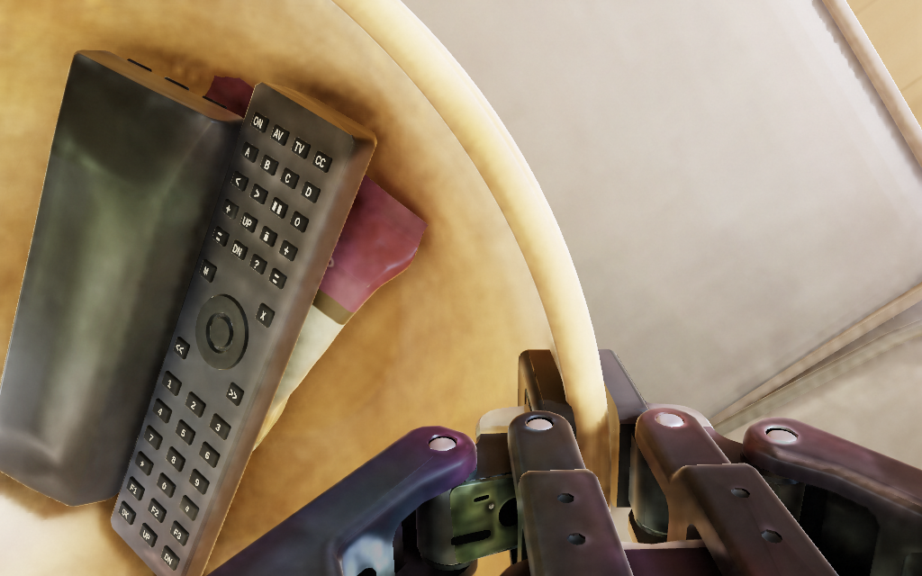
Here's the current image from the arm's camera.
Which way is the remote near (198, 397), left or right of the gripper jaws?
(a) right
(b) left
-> b
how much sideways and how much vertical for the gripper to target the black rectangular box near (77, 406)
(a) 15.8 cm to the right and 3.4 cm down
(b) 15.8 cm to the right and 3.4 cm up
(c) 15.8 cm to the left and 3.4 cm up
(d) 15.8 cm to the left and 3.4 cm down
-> d
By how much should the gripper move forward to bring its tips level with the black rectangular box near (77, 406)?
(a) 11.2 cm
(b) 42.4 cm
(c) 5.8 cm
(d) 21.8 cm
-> c
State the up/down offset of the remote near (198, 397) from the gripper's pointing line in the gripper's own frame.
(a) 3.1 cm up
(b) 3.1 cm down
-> b
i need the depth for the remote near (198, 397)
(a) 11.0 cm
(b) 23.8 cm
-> b
